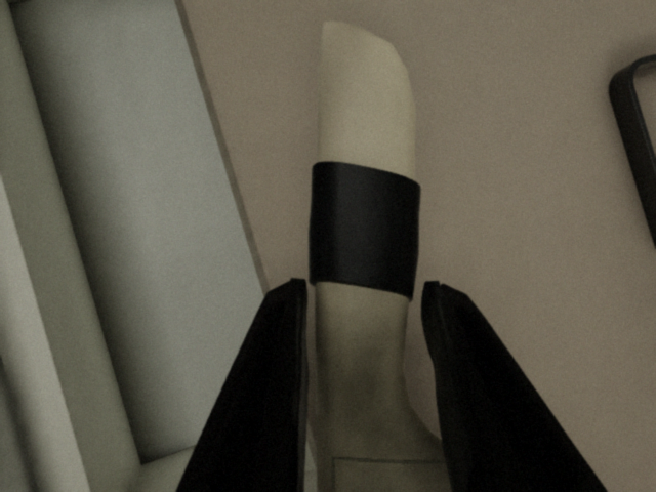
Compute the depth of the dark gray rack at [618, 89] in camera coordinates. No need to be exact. 21 cm
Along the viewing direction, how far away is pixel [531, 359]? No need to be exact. 19 cm
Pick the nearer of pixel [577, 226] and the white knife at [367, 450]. The white knife at [367, 450]
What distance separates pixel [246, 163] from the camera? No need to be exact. 18 cm
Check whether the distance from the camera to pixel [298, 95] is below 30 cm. Yes
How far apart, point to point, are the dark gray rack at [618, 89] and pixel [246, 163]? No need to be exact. 14 cm
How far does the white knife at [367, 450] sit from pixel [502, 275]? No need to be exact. 10 cm
